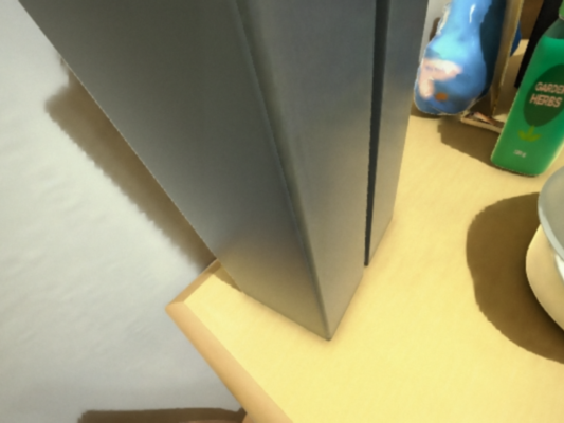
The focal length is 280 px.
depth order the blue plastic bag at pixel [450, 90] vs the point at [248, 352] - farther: the blue plastic bag at pixel [450, 90]
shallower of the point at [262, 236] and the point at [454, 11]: the point at [262, 236]
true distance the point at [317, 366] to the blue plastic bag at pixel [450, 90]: 0.456m
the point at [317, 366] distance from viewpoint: 0.282m
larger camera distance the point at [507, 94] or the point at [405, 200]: the point at [507, 94]
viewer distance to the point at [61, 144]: 0.225m
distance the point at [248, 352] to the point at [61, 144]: 0.266m
